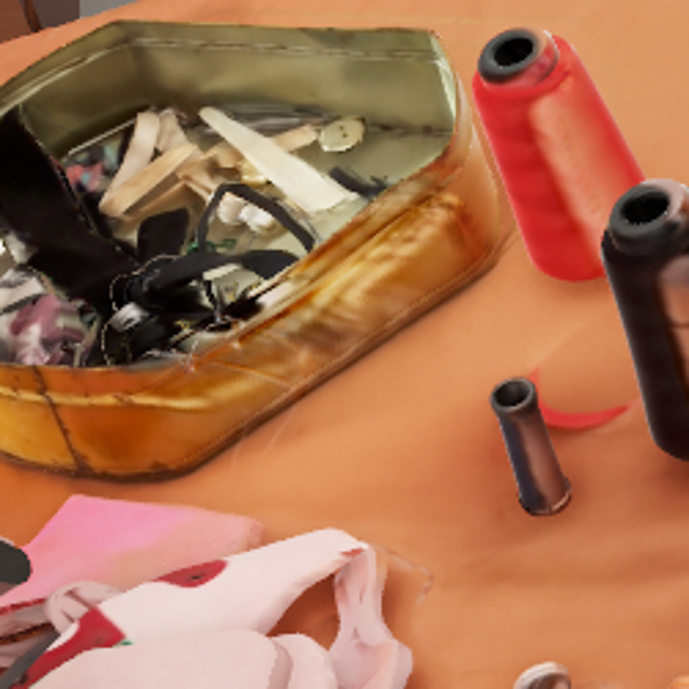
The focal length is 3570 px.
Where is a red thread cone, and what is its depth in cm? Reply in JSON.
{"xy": [572, 155], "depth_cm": 141.9}
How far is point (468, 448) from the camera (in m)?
1.413
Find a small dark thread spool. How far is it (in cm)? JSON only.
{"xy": [550, 495], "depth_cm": 136.4}
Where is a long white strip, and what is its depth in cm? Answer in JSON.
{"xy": [278, 166], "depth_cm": 158.0}
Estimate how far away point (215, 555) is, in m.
1.399
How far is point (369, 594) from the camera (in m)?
1.345
